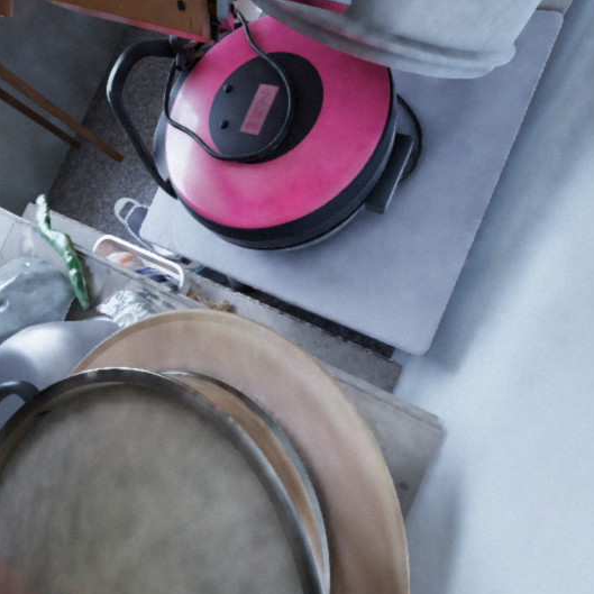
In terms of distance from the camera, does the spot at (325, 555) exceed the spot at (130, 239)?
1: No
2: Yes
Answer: 1
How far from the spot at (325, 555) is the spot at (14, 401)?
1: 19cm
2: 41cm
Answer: 2
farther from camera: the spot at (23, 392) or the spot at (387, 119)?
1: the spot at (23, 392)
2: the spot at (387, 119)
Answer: 2
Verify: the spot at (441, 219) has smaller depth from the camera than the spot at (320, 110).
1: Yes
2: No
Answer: 2
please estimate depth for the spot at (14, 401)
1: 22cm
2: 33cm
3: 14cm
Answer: 2
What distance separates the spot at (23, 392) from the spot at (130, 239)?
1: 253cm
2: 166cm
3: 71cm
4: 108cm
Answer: 2
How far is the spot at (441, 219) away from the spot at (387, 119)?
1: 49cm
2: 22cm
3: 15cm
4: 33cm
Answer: 3
